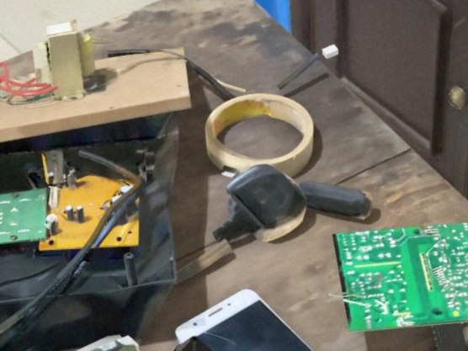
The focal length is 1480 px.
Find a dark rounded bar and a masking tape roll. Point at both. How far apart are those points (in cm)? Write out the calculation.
Dark rounded bar: pixel (340, 203), depth ≈ 113.5 cm
Masking tape roll: pixel (264, 100), depth ≈ 122.7 cm
Gap in the image plane ≈ 10.0 cm
Depth gap = 122.7 - 113.5 = 9.2 cm
Distance = sqrt(gap in the image plane^2 + depth gap^2) = sqrt(10.0^2 + 9.2^2) = 13.6 cm
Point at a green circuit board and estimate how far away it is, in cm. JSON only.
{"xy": [411, 281], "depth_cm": 104.3}
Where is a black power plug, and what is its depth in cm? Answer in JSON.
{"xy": [272, 212], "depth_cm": 112.5}
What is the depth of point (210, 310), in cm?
106.9
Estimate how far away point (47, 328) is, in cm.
103.3
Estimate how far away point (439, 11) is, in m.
1.584
